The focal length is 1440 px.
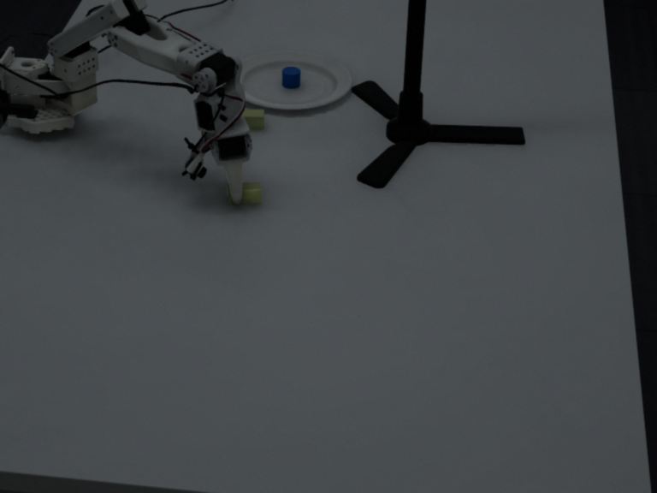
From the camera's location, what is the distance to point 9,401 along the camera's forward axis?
1421 millimetres

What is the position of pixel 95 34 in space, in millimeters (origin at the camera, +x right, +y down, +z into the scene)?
(-280, -254, 1729)

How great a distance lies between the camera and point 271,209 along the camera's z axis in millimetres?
1727

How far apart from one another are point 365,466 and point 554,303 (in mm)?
343

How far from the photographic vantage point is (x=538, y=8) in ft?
7.31

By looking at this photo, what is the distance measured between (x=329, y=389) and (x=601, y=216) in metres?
0.47

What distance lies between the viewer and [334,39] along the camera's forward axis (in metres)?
2.12

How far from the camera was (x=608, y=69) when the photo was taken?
2.06 m

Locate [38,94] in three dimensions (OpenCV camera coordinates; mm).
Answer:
(-370, -194, 1840)

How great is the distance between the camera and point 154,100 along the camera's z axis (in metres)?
1.95

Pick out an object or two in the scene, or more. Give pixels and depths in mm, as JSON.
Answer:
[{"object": "pale yellow block", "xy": [255, 191], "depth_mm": 1726}]

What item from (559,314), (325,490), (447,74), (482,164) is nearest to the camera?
(325,490)

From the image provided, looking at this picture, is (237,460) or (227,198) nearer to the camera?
(237,460)

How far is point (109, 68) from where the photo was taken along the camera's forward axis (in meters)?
2.02

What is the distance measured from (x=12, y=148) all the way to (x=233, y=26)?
45.7cm

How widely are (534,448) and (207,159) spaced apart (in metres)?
0.64

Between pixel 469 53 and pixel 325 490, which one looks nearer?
pixel 325 490

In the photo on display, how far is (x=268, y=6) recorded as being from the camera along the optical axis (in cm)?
220.6
